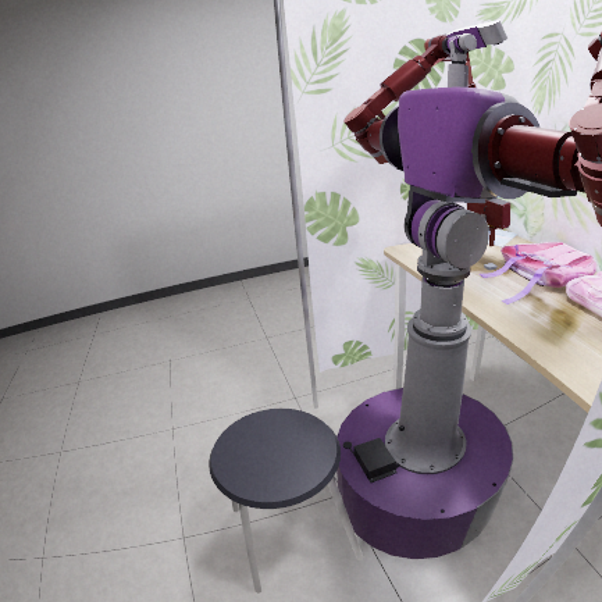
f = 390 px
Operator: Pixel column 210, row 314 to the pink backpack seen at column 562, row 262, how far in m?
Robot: About 2.210 m.
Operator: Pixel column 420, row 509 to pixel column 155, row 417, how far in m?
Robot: About 1.342 m.
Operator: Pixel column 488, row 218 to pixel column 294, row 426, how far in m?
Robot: About 0.883 m.
